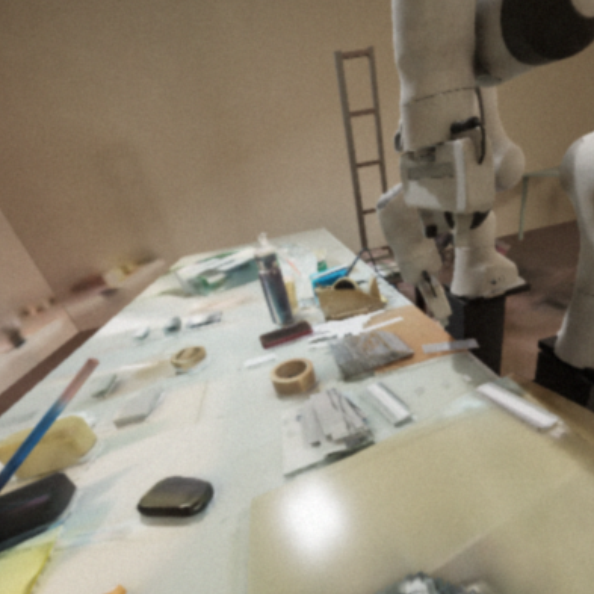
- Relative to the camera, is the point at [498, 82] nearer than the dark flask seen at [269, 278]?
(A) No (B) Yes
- (B)
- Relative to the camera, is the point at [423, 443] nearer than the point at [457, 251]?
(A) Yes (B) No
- (A)
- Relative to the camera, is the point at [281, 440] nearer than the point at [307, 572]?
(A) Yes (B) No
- (B)
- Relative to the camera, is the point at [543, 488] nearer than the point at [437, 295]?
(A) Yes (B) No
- (A)
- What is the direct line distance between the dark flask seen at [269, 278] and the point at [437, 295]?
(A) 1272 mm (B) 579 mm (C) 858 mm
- (B)
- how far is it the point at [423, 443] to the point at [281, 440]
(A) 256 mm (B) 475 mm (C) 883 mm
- (A)
